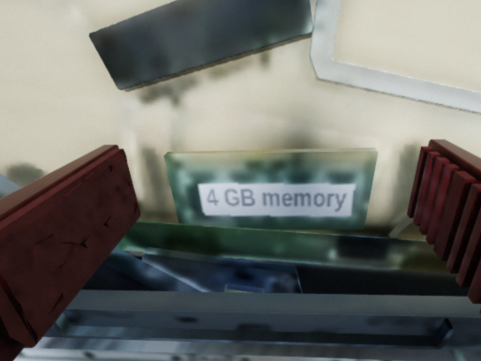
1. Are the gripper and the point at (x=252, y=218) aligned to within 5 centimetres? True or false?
true
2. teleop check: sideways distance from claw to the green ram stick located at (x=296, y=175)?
right: 0.8 centimetres
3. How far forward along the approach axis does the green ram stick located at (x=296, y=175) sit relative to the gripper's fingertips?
approx. 1.4 centimetres
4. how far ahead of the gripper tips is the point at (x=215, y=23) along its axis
approx. 1.4 centimetres
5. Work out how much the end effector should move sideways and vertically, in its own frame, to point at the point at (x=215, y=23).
left: 1.5 centimetres, up: 3.9 centimetres
